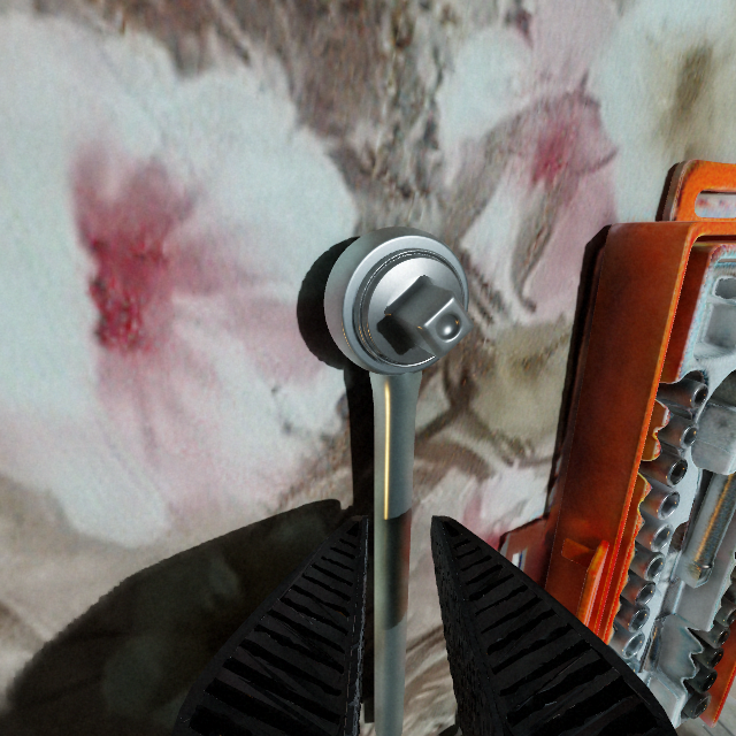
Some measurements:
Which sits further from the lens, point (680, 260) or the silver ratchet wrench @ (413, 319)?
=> point (680, 260)
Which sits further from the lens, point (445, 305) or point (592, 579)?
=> point (592, 579)
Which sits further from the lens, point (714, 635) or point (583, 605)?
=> point (714, 635)
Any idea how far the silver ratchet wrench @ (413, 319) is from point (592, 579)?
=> about 10.5 centimeters
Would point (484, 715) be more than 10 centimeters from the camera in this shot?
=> no
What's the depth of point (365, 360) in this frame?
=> about 8.7 centimeters
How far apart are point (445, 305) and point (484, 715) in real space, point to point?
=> about 6.7 centimeters
